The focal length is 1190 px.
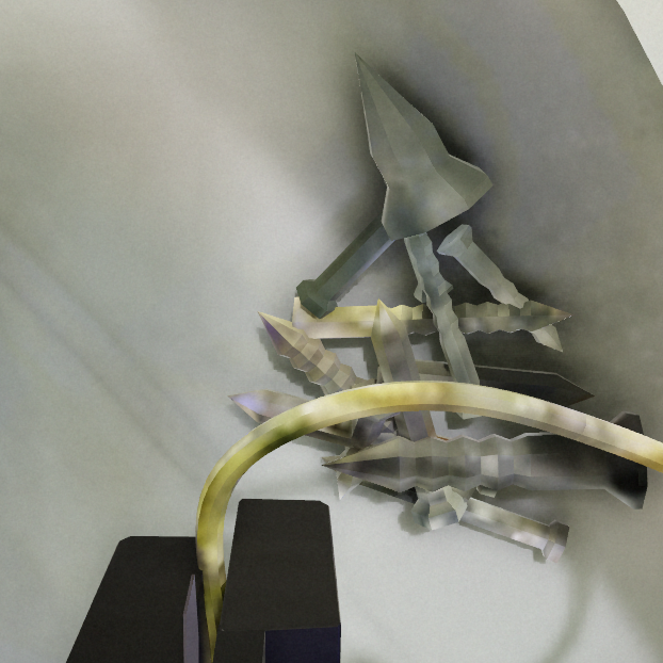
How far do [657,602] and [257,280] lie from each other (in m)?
0.060

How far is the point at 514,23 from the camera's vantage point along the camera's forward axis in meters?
0.111

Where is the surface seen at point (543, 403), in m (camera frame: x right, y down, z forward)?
(0.015, 0.005, 0.085)

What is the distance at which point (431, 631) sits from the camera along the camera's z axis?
14.7 centimetres

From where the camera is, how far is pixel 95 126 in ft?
0.403

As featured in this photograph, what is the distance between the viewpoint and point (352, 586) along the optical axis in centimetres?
14.6

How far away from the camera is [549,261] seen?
4.80 inches

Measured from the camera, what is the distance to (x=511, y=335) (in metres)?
0.127

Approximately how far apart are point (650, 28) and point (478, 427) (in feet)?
0.252

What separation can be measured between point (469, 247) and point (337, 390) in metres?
0.021

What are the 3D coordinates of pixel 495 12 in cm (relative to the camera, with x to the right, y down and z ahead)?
(1.5, -3.0, 11.1)

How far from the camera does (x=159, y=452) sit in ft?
0.453

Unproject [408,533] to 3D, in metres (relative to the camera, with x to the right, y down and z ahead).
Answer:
(0.009, 0.024, 0.141)

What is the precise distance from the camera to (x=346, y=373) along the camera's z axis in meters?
0.125

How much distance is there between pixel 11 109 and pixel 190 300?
28mm

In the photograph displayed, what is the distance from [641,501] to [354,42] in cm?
5.4

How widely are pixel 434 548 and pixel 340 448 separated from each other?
1.7 centimetres

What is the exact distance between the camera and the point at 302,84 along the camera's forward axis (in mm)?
117
